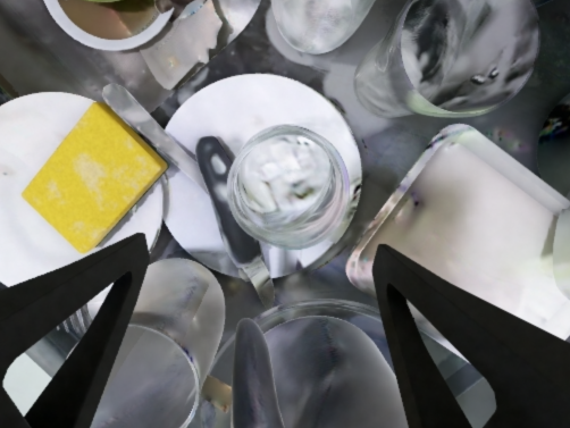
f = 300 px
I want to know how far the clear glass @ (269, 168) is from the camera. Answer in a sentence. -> It's about 27.1 cm away.
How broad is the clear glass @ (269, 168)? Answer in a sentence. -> I'd say 6.6 cm.
